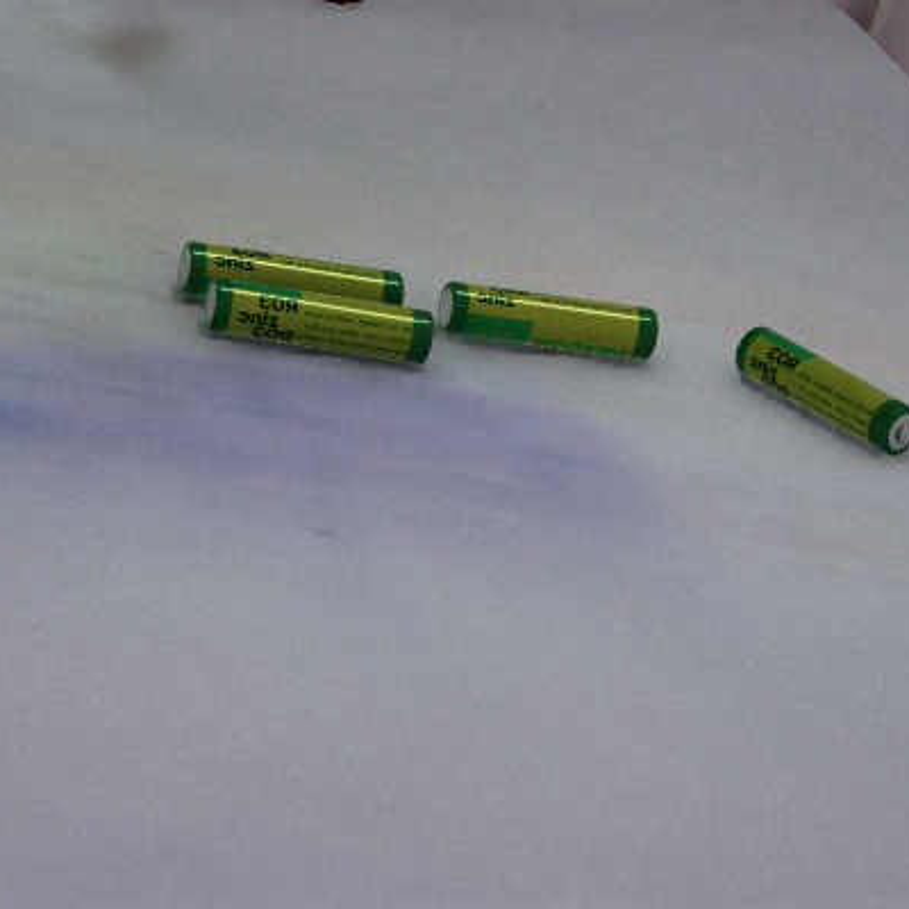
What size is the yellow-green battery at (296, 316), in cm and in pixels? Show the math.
True size ~ 4.4 cm
Edge pixels: (204, 302), (433, 339)
Size in pixels = sqrt((433 - 204)**2 + (339 - 302)**2) = 232 px
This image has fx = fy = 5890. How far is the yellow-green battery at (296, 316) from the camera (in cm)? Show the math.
Distance from the camera = focal length * true size / size in pixels = 5890 * 4.4 / 232 = 111.7 cm
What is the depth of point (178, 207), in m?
1.18
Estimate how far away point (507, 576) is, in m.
1.02
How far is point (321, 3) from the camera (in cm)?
135.2
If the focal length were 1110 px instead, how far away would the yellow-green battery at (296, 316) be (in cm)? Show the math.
Distance from the camera = focal length * true size / size in pixels = 1110 * 4.4 / 232 = 21.1 cm
